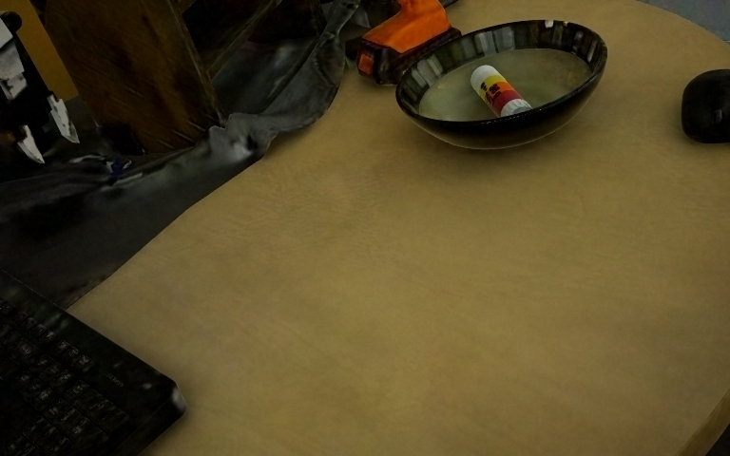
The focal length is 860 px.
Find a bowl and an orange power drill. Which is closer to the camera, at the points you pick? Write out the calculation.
Bowl: at (424, 93), depth ≈ 86.6 cm
Orange power drill: at (427, 20), depth ≈ 98.6 cm
Compare the depths: 86.6 < 98.6
Closer: bowl
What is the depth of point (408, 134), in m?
0.885
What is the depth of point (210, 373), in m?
0.667
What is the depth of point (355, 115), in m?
0.957
